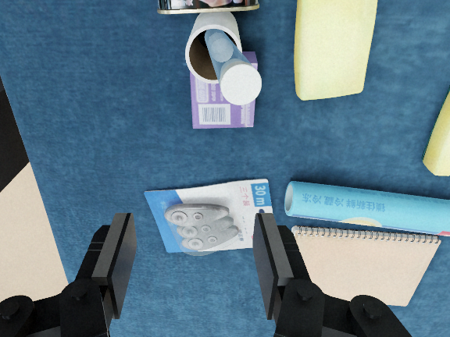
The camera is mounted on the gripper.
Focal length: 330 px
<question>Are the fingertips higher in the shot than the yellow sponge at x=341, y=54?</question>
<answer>No.</answer>
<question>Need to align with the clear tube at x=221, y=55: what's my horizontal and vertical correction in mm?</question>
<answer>Roughly 15 mm right and 55 mm up.</answer>
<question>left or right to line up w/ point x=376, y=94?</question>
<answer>Easy: right.</answer>
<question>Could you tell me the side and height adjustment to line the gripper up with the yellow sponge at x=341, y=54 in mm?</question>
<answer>About 138 mm right and 30 mm up.</answer>
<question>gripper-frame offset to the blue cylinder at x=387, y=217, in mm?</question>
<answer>Go 235 mm right, 163 mm down and 215 mm forward.</answer>
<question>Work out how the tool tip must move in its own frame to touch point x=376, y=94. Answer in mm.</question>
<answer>In the end effector's own frame, reaching point x=376, y=94 takes a move of 201 mm right, 19 mm down and 254 mm forward.</answer>
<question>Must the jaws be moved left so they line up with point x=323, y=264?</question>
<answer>No.</answer>
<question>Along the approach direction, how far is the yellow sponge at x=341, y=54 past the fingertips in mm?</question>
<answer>The yellow sponge at x=341, y=54: 222 mm.</answer>
